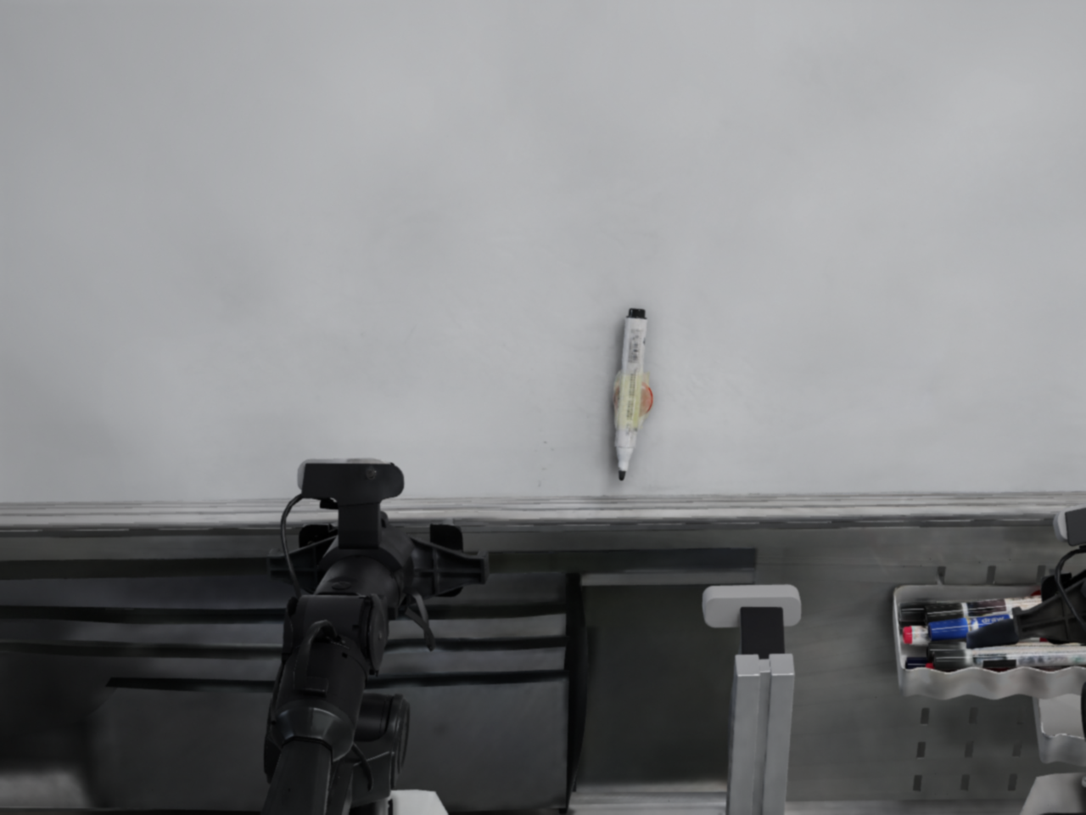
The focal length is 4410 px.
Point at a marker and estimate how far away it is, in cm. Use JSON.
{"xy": [629, 383], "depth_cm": 333.1}
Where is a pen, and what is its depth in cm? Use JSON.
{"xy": [998, 661], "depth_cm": 344.4}
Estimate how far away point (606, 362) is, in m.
3.359
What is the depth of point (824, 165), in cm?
335.7
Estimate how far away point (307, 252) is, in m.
3.351
